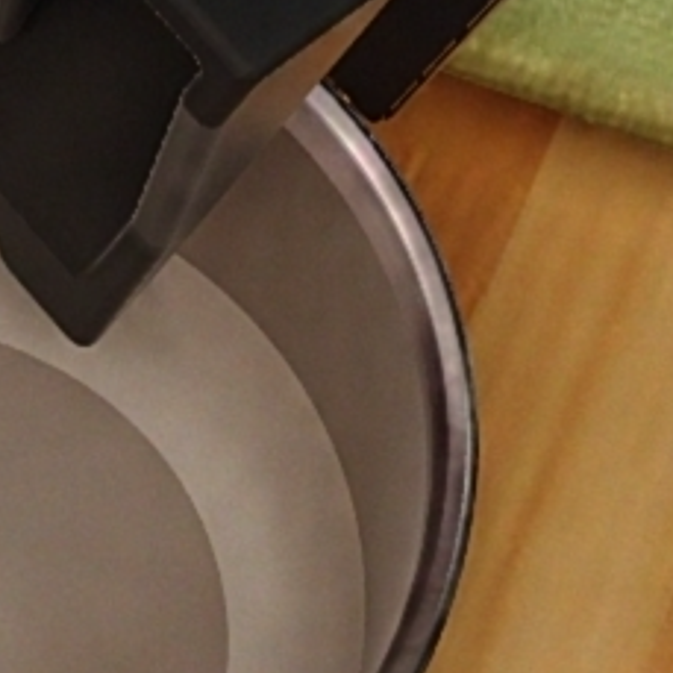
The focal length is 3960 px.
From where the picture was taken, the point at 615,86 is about 41.3 centimeters away.
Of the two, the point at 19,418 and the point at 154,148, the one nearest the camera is the point at 154,148.
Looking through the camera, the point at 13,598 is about 39.2 centimeters away.
